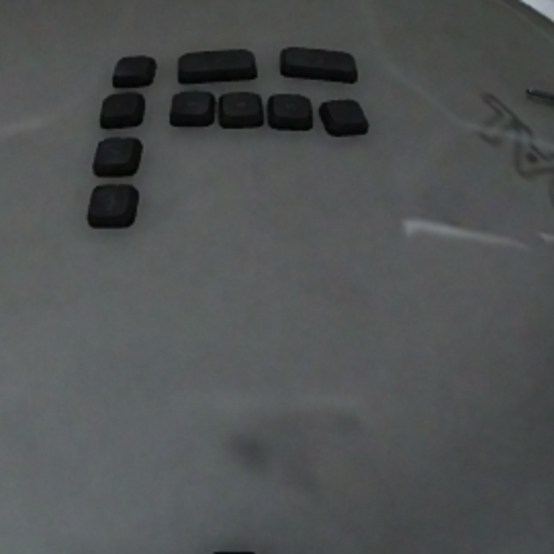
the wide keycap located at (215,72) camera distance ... 200 mm
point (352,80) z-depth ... 208 mm
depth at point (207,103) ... 191 mm
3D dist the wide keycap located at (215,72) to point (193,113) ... 28 mm
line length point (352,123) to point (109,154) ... 98 mm
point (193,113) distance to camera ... 188 mm
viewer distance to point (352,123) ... 193 mm
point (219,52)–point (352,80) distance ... 60 mm
